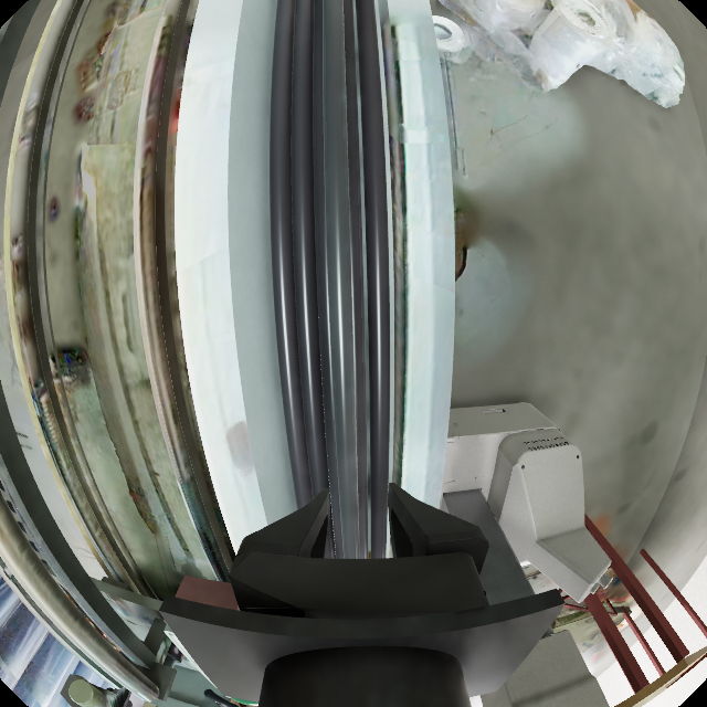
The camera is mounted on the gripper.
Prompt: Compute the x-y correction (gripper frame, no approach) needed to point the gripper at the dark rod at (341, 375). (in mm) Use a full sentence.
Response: It's 10 mm to the left and 48 mm up in the gripper's frame.

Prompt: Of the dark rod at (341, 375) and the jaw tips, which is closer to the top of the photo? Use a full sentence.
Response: The dark rod at (341, 375) is nearer the top of the photo than the jaw tips.

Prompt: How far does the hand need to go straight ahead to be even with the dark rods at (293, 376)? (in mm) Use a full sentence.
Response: In the pointing direction, the distance still to close between the jaws and the dark rods at (293, 376) is 73 mm.

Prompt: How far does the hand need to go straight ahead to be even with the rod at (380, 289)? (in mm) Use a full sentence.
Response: In the pointing direction, the distance still to close between the jaws and the rod at (380, 289) is 70 mm.

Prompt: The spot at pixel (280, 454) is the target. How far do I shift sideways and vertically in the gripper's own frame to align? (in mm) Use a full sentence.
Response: It's 56 mm to the left and 15 mm down in the gripper's frame.

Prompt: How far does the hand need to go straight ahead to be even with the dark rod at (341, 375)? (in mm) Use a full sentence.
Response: In the pointing direction, the distance still to close between the jaws and the dark rod at (341, 375) is 60 mm.

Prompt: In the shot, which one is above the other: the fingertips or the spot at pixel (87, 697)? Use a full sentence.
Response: In the shot, the fingertips are above the spot at pixel (87, 697).

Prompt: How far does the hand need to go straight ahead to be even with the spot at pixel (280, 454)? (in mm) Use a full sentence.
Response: In the pointing direction, the distance still to close between the jaws and the spot at pixel (280, 454) is 67 mm.

